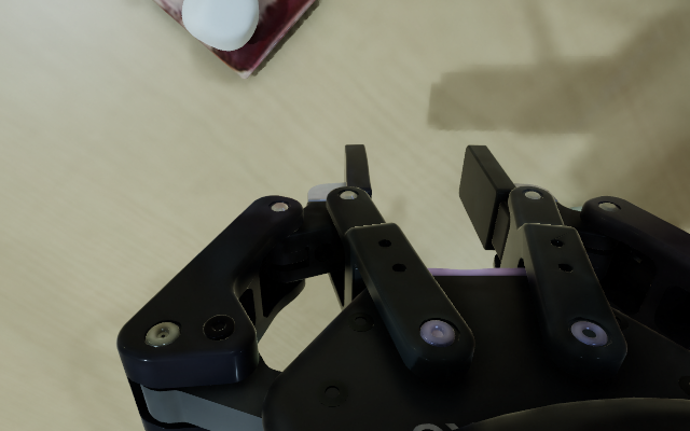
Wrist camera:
I'm trying to aim at the spot at (284, 63) — tell me the sideways and up/down shift. Answer in centimeters. No need to be exact. Answer: Left: 5 cm, then up: 2 cm
For a straight-on approach to the spot at (35, 394), what lateral and vertical repositioning does the gripper need first? Answer in centimeters. No need to be exact. Answer: Left: 25 cm, then down: 22 cm
How far apart sideways are the gripper tips and the spot at (180, 174), and in what direction? Answer in centimeters. No need to be exact. Answer: Left: 11 cm
Approach-axis distance from fingertips to the spot at (284, 63), please. Answer in centimeters. No need to be exact. Answer: 7 cm
